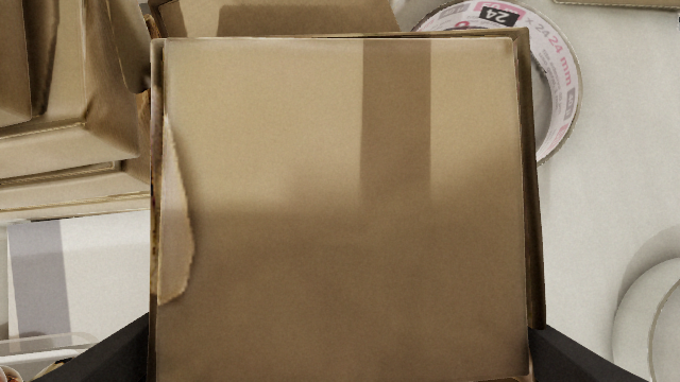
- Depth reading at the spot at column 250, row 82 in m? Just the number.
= 0.100
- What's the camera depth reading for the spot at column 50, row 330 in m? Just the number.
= 0.189
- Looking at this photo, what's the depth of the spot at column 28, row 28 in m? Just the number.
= 0.114
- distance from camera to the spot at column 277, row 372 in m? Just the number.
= 0.093
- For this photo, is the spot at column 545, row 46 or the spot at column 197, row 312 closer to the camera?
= spot at column 197, row 312
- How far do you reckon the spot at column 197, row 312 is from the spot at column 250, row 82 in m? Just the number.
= 0.048
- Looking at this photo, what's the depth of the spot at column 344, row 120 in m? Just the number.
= 0.100
